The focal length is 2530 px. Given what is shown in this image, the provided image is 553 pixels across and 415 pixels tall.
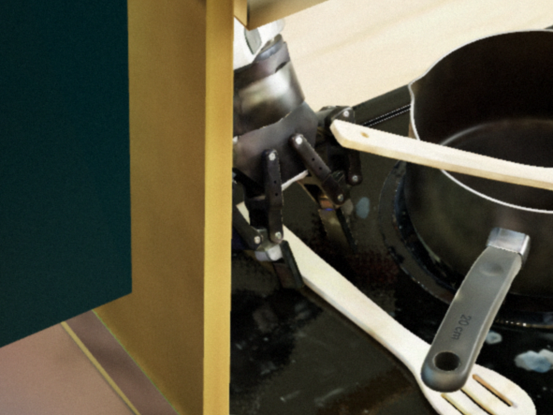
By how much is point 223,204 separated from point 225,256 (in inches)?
1.02

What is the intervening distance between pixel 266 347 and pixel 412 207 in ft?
0.510

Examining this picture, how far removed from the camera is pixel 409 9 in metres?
3.559

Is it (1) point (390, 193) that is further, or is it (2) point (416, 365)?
(1) point (390, 193)

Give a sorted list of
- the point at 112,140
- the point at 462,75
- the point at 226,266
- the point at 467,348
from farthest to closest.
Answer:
the point at 462,75, the point at 467,348, the point at 226,266, the point at 112,140

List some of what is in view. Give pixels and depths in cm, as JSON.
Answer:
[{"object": "wooden slotted utensil", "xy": [369, 312], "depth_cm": 181.5}]

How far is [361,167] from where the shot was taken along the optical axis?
1851 mm

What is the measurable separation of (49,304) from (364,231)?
999 mm

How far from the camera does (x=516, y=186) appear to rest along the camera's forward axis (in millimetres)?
1908

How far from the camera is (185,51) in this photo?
0.894 meters

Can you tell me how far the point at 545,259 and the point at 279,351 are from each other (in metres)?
0.199

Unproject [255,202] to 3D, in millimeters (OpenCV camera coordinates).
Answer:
(-15, -3, 1816)

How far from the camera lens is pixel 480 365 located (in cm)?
179.0

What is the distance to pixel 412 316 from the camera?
5.986 ft

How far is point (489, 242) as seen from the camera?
5.801 feet

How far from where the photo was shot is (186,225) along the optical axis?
3.117ft

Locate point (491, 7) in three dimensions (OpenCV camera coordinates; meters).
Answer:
(0.304, -0.283, 3.568)

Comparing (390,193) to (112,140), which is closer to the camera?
(112,140)
